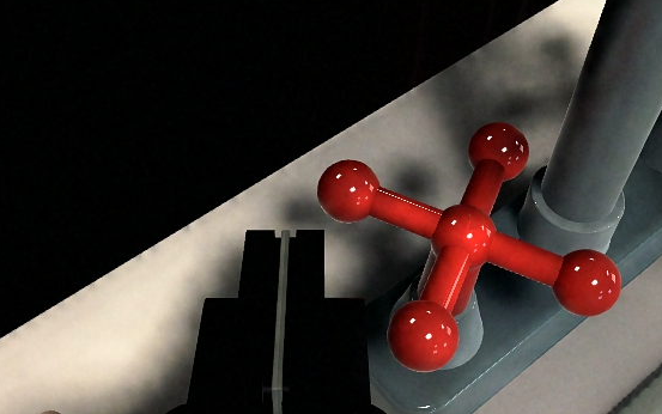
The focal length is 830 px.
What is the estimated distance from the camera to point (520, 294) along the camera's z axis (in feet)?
0.65

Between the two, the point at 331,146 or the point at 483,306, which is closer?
the point at 483,306

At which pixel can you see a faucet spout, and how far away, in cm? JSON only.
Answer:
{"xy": [606, 97], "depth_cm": 16.2}

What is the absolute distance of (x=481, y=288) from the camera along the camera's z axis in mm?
200

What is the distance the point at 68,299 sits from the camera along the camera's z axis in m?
0.22

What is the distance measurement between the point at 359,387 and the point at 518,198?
0.10m

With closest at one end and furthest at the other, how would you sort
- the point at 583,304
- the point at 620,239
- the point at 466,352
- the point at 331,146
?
1. the point at 583,304
2. the point at 466,352
3. the point at 620,239
4. the point at 331,146

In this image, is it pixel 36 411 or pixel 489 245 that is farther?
pixel 36 411

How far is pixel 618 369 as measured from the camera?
21.1 centimetres

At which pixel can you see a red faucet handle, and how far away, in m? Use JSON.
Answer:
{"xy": [424, 327], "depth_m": 0.144}

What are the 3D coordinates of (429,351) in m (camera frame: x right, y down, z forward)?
(0.017, 0.025, 0.144)

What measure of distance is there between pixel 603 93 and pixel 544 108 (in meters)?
0.10

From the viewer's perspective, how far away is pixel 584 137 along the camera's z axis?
173 millimetres

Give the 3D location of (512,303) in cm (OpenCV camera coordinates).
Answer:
(4.3, 2.3, 19.8)

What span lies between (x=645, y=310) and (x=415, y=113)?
0.295 ft

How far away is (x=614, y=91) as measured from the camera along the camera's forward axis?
0.524 ft

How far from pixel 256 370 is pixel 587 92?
0.09 m

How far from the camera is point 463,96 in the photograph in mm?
267

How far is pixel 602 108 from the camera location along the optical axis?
0.539ft
